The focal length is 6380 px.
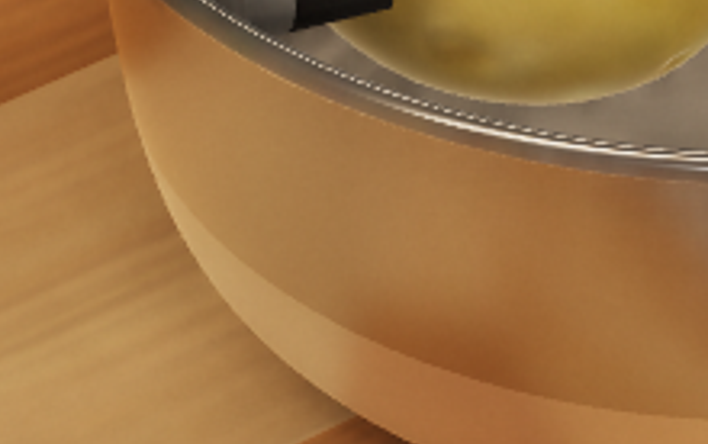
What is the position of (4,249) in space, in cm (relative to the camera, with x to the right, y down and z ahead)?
(-3.2, 0.3, 59.0)

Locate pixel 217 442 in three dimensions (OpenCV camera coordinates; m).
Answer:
(-0.012, 0.020, 0.567)

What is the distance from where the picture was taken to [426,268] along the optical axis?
20.98 inches

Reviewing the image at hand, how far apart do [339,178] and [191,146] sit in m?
0.02

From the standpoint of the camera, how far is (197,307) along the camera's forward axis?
0.58 meters

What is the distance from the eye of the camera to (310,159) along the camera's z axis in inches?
21.03

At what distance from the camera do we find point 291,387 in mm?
573

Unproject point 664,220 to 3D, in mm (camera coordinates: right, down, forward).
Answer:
(25, 0, 520)

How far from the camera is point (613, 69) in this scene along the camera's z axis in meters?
0.56

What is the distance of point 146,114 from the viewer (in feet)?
1.84

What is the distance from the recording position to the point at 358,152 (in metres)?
0.53

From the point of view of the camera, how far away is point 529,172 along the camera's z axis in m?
0.52

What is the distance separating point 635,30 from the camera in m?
0.56
